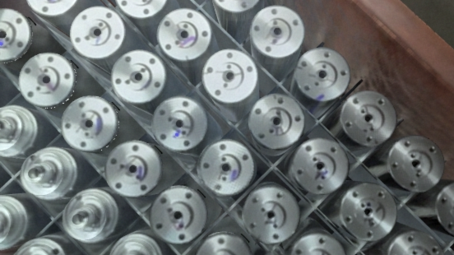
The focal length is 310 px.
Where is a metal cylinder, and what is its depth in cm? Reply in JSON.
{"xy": [283, 126], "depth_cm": 21.3}
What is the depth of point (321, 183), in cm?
21.0
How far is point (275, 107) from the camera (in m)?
0.214
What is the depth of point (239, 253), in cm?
20.6
